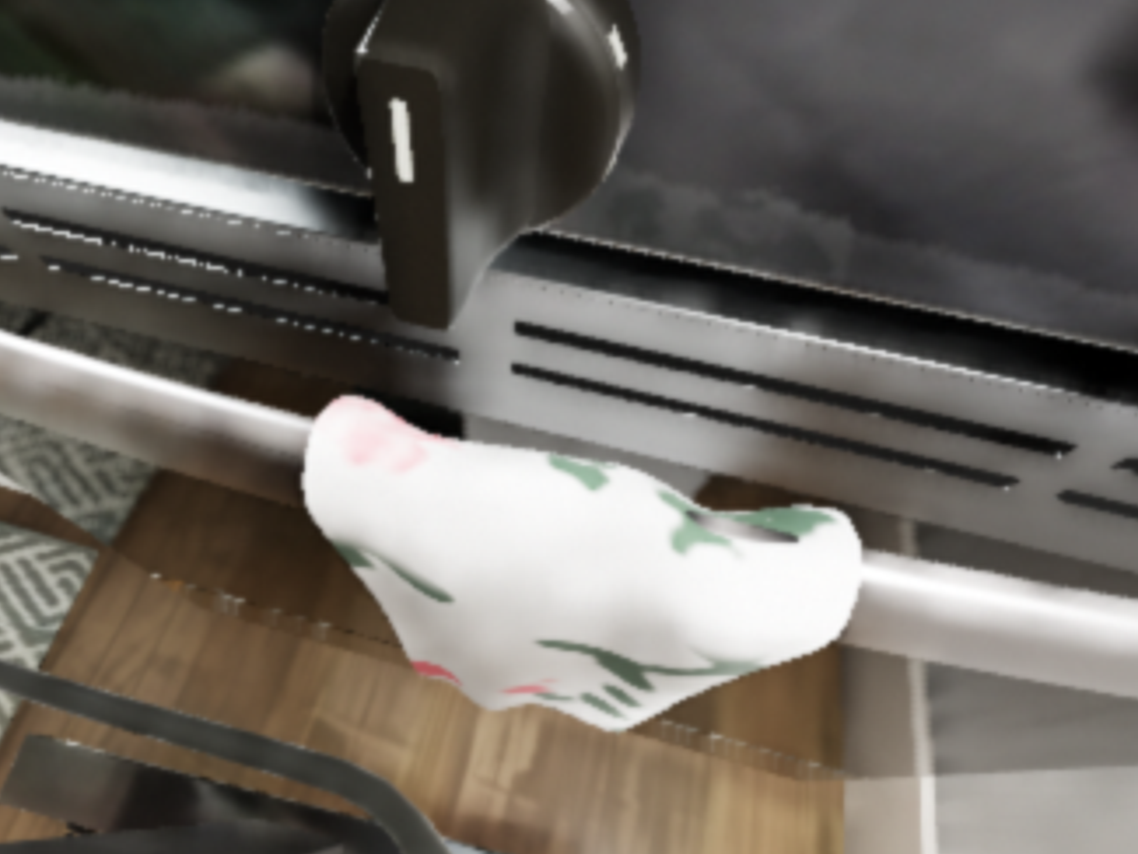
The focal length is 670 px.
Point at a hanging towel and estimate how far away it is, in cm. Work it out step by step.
Pixel: (565, 540)
Opposite edges: (322, 529), (820, 647)
Size in pixels = √((820 - 322)² + (647 - 529)²) = 512 px
True size ≈ 11.1 cm
Depth = focal length × true size / size in pixels = 670 × 11.1 / 512 = 14.5 cm
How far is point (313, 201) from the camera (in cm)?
17.2
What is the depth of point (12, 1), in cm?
13.0
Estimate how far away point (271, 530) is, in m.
0.429
